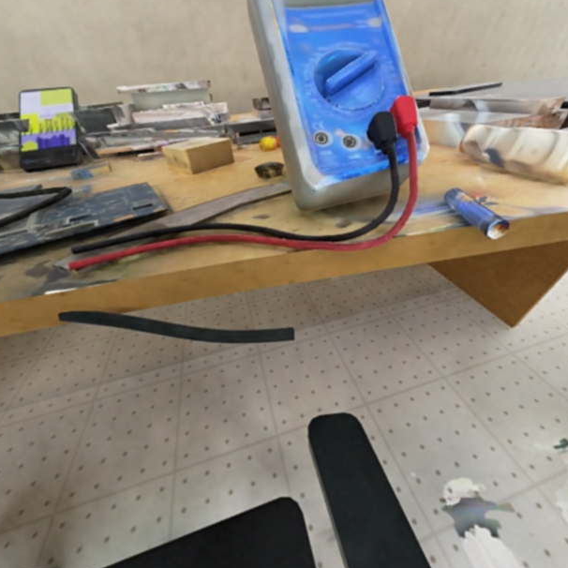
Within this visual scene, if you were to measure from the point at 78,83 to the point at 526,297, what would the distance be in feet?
5.571

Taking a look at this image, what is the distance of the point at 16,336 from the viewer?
112.7cm

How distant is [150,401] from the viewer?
2.729 ft

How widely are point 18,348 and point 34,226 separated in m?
1.423

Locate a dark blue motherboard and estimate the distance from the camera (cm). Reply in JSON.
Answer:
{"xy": [112, 216], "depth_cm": 17.2}

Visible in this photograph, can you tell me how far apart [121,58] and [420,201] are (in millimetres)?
1007

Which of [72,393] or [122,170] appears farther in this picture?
[72,393]

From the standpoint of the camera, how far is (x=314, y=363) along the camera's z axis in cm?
89.2

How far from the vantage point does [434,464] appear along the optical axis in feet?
2.059

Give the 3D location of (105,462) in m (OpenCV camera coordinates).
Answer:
(-0.541, 0.543, 0.701)

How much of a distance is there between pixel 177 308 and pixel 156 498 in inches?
29.49

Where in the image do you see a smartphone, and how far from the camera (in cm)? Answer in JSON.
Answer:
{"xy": [56, 138], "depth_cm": 36.5}

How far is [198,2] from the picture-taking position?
67.5 cm

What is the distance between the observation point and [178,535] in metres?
0.569

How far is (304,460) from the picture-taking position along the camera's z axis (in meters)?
0.661

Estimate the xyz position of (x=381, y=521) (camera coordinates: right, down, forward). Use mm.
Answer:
(60, 146, 138)

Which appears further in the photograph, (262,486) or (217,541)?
(262,486)

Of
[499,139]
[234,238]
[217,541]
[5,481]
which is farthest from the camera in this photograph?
[5,481]

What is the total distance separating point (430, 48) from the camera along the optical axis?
2.890 feet
